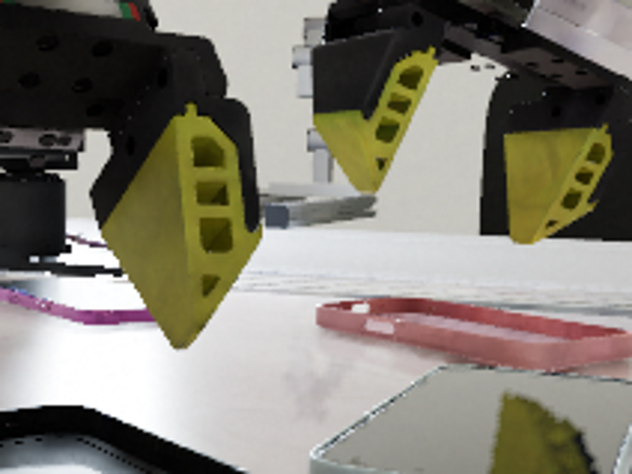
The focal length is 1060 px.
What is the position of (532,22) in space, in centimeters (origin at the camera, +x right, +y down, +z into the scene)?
(8.5, -8.5, 43.5)

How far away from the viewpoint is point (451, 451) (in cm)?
27.5

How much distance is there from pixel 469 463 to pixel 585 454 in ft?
0.110

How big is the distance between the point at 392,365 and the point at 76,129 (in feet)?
0.591

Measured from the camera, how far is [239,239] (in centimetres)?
29.8

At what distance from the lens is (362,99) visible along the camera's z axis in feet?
1.450

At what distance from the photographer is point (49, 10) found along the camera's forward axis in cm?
28.5

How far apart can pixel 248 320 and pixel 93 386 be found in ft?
0.605

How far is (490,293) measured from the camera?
2.308 ft

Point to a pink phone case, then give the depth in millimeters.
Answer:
(591, 347), 460 millimeters

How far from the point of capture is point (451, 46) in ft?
1.652

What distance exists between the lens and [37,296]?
0.579m

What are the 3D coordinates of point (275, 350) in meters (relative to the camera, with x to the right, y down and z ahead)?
(-0.018, 0.052, 0.480)

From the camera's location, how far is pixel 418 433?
0.292 meters
